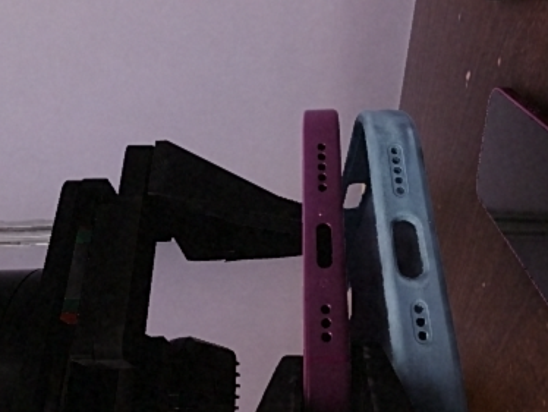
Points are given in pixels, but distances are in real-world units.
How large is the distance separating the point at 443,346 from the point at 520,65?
22.2cm

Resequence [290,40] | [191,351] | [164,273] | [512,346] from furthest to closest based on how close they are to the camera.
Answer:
[164,273] > [290,40] > [512,346] > [191,351]

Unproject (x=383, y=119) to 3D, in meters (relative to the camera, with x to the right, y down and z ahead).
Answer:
(0.024, -0.019, 0.108)

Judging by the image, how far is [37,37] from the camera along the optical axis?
1.890ft

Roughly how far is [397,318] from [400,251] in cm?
3.2

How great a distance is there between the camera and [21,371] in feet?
0.494

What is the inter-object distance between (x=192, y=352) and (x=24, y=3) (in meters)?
0.465

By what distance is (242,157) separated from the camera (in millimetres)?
710

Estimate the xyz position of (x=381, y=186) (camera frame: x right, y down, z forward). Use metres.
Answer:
(0.021, -0.004, 0.099)

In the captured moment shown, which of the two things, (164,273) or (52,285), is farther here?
(164,273)

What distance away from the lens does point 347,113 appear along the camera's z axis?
2.122 ft

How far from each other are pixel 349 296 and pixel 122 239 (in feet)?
1.967

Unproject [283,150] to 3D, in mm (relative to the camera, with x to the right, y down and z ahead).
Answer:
(15, -76, 698)

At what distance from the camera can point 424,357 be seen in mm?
86

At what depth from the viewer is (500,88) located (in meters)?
0.268

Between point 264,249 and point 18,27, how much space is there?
0.491m

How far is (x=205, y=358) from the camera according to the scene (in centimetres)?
25.0

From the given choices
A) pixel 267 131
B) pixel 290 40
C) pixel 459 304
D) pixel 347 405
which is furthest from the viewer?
pixel 267 131

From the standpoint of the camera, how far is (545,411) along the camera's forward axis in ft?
0.825

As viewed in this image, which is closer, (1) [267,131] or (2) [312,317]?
(2) [312,317]

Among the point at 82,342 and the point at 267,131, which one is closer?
the point at 82,342

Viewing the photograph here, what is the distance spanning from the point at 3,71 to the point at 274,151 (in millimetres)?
328

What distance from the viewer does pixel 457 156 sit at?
14.63 inches
